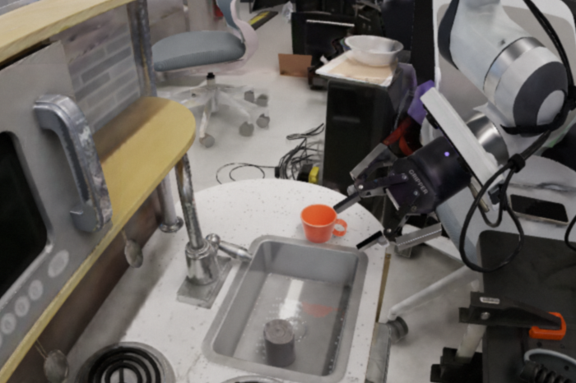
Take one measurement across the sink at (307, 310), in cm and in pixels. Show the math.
True size: about 18.6 cm
Endpoints: (226, 294), (356, 321)
Size in pixels = sqrt((356 - 226)^2 + (321 - 294)^2) = 133 px
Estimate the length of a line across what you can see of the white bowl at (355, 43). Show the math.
True size: about 20.4 cm
Endpoints: (344, 50), (402, 50)
Size in pixels = 402 - 344 = 58 px
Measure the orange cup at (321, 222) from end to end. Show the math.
True size: about 5.7 cm
Endpoints: (302, 227), (338, 218)
Size in pixels = sqrt((338 - 302)^2 + (227 - 218)^2) = 37 px
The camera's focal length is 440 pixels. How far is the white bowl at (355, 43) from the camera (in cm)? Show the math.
Depth = focal length * true size / size in pixels = 440 * 20.4 / 58 = 154.8 cm
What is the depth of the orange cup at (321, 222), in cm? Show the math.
Depth = focal length * true size / size in pixels = 440 * 5.7 / 37 = 67.8 cm
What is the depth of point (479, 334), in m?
0.37
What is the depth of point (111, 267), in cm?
60.3
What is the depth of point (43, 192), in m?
0.26
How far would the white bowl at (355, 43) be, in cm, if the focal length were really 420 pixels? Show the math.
Depth = focal length * true size / size in pixels = 420 * 20.4 / 58 = 147.7 cm
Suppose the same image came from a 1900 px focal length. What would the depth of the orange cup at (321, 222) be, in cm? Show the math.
Depth = focal length * true size / size in pixels = 1900 * 5.7 / 37 = 292.7 cm
